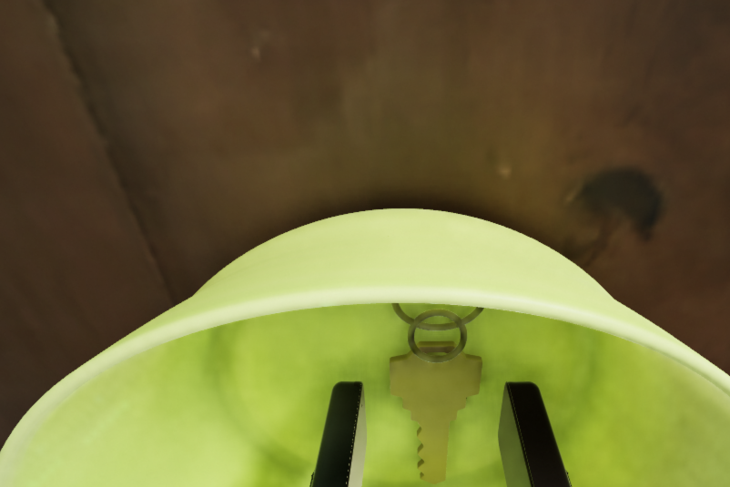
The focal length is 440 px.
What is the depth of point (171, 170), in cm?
8.5
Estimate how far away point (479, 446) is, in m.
0.124
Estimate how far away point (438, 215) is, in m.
0.073
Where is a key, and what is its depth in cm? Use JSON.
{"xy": [456, 380], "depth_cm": 10.8}
